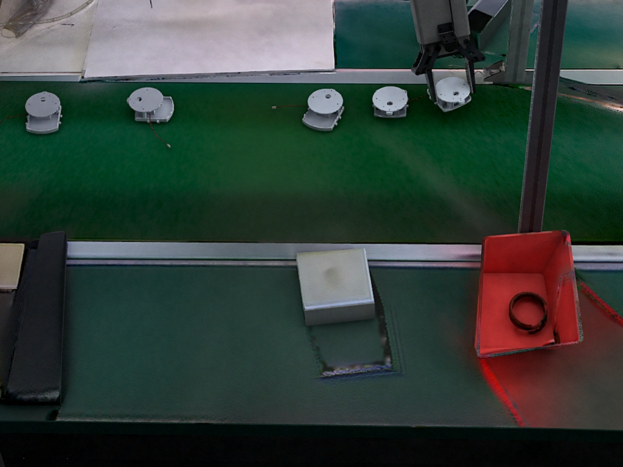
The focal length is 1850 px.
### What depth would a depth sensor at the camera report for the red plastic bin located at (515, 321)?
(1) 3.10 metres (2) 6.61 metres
1

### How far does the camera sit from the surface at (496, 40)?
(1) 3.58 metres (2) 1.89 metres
1

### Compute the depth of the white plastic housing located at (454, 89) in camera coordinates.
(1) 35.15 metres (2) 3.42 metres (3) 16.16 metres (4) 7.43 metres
2

